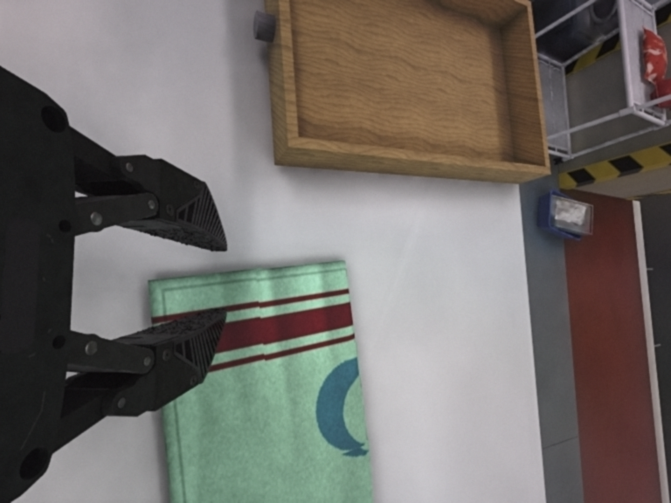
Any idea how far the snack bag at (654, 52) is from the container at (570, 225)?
about 771 mm
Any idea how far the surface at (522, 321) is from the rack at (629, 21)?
about 1690 mm
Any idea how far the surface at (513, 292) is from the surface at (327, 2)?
about 353 mm
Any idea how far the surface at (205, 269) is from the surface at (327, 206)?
about 110 mm
